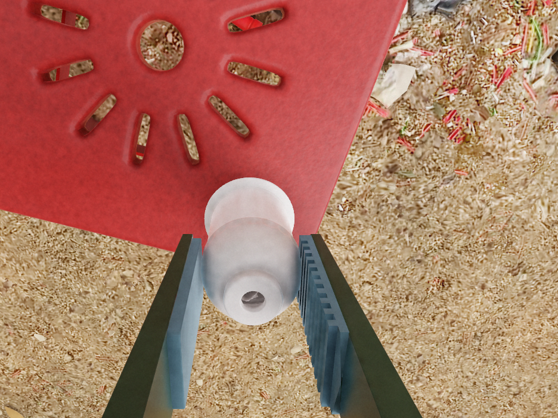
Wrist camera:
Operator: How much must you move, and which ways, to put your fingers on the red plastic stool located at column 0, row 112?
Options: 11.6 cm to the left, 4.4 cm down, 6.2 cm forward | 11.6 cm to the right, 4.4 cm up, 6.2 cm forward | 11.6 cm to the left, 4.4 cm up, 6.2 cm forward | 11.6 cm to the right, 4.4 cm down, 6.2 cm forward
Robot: 11.6 cm to the left, 4.4 cm up, 6.2 cm forward
